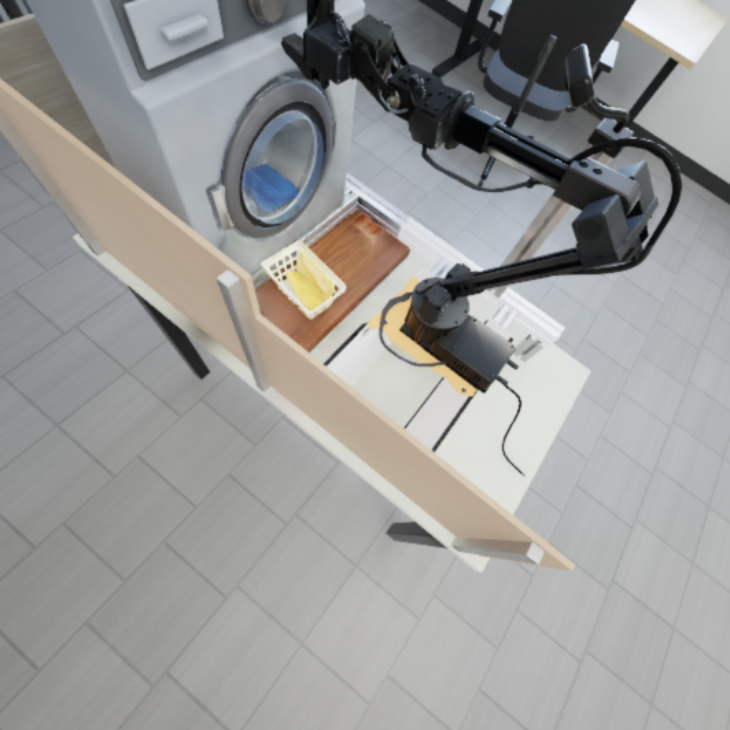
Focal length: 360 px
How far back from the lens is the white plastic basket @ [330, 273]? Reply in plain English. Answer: It's roughly 74.6 cm from the lens.
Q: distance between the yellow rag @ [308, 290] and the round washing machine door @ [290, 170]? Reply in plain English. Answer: Around 21.9 cm.
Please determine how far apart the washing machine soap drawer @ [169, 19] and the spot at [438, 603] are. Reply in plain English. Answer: The distance is about 163.1 cm.
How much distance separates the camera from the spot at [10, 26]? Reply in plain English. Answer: Approximately 57.5 cm.
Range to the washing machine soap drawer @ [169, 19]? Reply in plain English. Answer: Approximately 38.4 cm.
